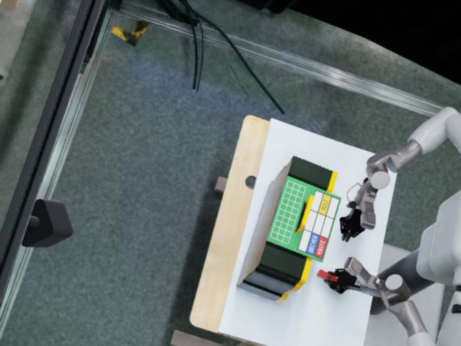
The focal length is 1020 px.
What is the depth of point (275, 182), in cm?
343.4
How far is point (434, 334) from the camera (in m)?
3.960
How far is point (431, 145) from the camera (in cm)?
338.3
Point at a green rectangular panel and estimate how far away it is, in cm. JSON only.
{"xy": [322, 209], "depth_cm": 323.6}
